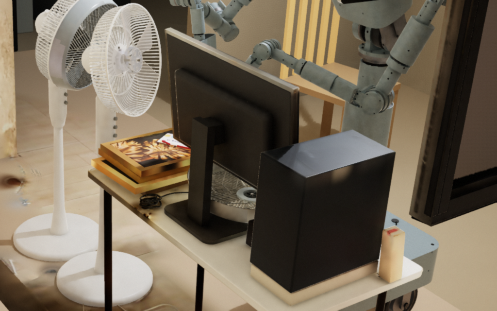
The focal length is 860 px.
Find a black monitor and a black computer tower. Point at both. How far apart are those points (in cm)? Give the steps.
Black monitor: at (239, 136), depth ~ 223.2 cm
Black computer tower: at (296, 257), depth ~ 200.7 cm
Difference across the image ~ 31.6 cm
Depth difference = 223.2 - 200.7 = 22.5 cm
Distance = sqrt(difference across the image**2 + depth difference**2) = sqrt(31.6**2 + 22.5**2) = 38.8 cm
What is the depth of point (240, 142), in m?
2.24
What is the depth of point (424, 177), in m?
2.03
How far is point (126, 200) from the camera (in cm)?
248.3
